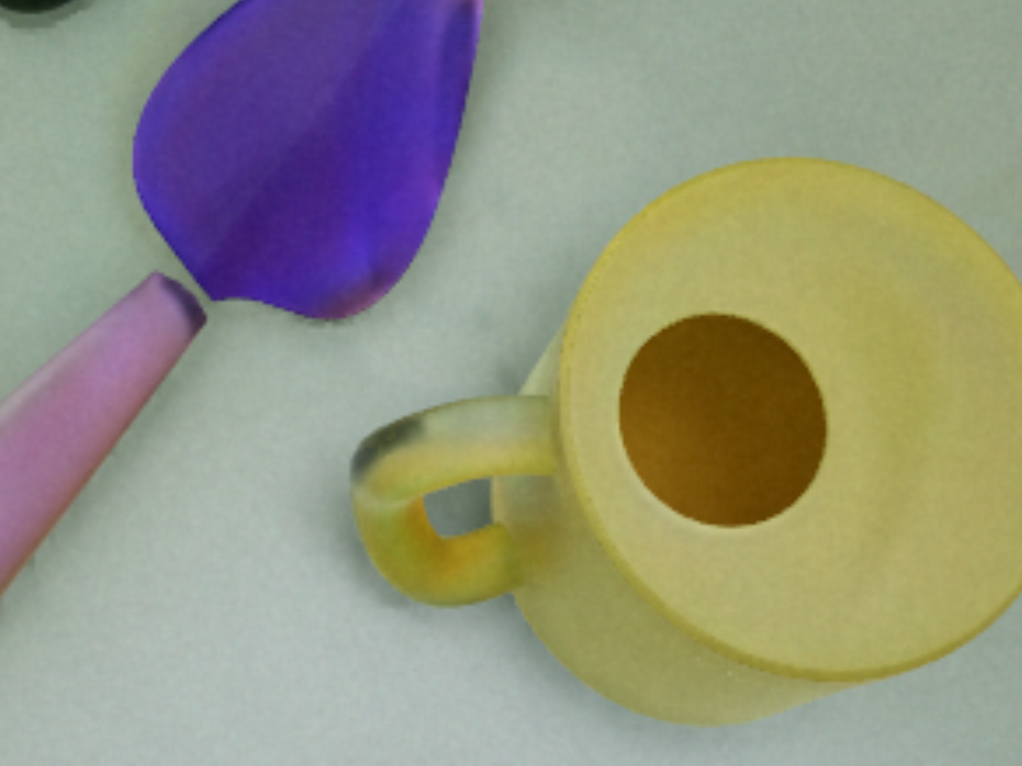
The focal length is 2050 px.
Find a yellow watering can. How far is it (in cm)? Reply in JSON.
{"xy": [883, 508], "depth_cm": 36.9}
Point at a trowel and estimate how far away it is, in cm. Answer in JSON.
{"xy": [292, 215], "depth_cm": 49.7}
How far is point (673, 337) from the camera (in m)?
0.492
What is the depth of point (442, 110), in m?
0.501
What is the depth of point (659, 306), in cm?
38.0
